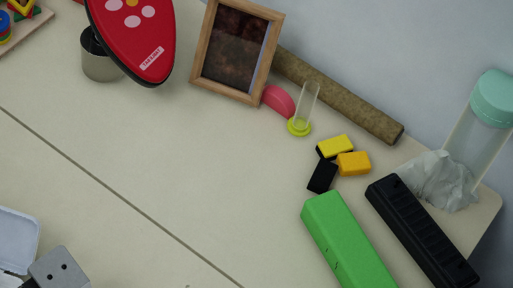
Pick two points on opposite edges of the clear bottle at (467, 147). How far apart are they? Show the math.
Real size ≈ 7.4 cm
Edges: (448, 135), (491, 163)
Size in the image = √((491 − 448)² + (163 − 135)²) = 51 px
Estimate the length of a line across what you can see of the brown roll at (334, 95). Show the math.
Real size ≈ 3.9 cm
Edges: (328, 105), (342, 85)
Size in the image = √((342 − 328)² + (105 − 85)²) = 24 px
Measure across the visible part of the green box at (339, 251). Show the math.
Real size ≈ 6.7 cm
Edges: (326, 260), (365, 235)
Size in the image = √((365 − 326)² + (260 − 235)²) = 46 px
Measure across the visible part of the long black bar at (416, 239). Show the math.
Real size ≈ 5.8 cm
Edges: (405, 249), (436, 224)
Size in the image = √((436 − 405)² + (249 − 224)²) = 40 px
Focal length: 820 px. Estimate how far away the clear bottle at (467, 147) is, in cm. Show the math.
Depth = focal length × real size ÷ size in the image = 820 × 7.4 ÷ 51 = 119.0 cm
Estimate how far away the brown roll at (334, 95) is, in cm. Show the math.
Depth = focal length × real size ÷ size in the image = 820 × 3.9 ÷ 24 = 133.2 cm
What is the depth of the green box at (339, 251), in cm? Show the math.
Depth = focal length × real size ÷ size in the image = 820 × 6.7 ÷ 46 = 119.4 cm
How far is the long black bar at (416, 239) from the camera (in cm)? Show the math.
Depth = focal length × real size ÷ size in the image = 820 × 5.8 ÷ 40 = 118.9 cm
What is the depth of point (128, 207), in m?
1.18
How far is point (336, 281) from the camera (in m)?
1.16
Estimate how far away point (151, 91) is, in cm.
130.0
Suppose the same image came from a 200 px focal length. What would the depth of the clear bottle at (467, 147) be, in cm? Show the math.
Depth = focal length × real size ÷ size in the image = 200 × 7.4 ÷ 51 = 29.0 cm
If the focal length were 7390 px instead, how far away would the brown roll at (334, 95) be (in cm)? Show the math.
Depth = focal length × real size ÷ size in the image = 7390 × 3.9 ÷ 24 = 1200.9 cm
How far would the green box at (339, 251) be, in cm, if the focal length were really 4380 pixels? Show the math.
Depth = focal length × real size ÷ size in the image = 4380 × 6.7 ÷ 46 = 638.0 cm
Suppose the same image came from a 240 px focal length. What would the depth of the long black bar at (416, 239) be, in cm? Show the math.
Depth = focal length × real size ÷ size in the image = 240 × 5.8 ÷ 40 = 34.8 cm
